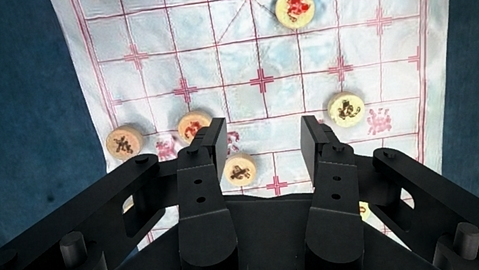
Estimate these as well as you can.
fingertip advance needed to reach the spot at (x=55, y=1) - 2.3 inches
lateral correction for the spot at (x=421, y=53) - right 4.5 inches
the spot at (x=365, y=105) lateral offset from the fingertips - right 3.1 inches
